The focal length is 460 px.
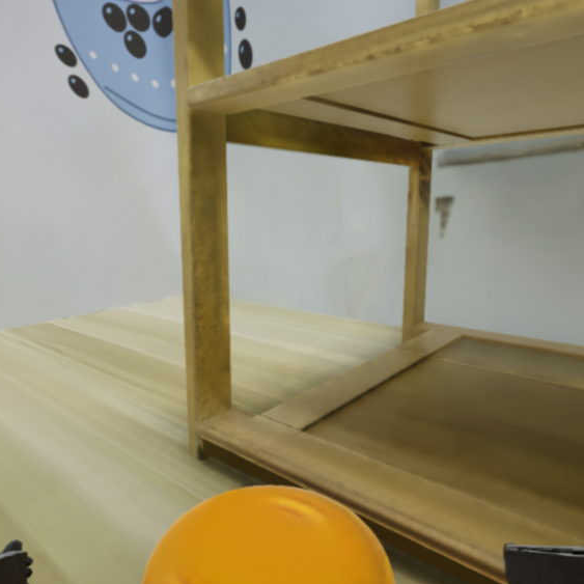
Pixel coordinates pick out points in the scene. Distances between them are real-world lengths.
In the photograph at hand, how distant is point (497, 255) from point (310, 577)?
0.331 m

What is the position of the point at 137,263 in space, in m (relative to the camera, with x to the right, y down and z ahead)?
(-0.186, -0.034, 0.543)

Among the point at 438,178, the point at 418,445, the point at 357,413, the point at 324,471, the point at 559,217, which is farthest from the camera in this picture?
the point at 438,178

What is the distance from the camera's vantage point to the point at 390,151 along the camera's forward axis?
296 mm

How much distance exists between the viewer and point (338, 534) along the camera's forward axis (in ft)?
0.322

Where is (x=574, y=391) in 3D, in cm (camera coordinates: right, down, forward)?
(13.7, 4.8, 23.2)

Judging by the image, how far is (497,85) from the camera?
0.168 m

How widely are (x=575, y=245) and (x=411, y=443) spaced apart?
0.231 meters

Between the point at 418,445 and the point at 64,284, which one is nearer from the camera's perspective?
the point at 418,445

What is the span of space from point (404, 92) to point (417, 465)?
0.136m

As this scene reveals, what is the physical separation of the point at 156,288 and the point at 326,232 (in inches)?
9.62

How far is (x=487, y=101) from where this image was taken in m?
0.194

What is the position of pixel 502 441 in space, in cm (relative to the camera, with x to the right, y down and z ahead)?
(8.1, 5.8, 18.4)

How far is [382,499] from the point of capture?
0.144m

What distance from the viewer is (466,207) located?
14.67 inches

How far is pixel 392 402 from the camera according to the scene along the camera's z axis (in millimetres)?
219

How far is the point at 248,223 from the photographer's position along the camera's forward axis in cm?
50.8

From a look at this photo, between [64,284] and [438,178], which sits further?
[64,284]

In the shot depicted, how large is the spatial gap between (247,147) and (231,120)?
0.289 metres

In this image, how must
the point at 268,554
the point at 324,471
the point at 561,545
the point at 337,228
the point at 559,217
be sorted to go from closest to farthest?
the point at 268,554, the point at 561,545, the point at 324,471, the point at 559,217, the point at 337,228

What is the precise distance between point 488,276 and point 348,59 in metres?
0.290

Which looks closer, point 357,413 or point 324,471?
point 324,471

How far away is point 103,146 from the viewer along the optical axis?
1.594 ft
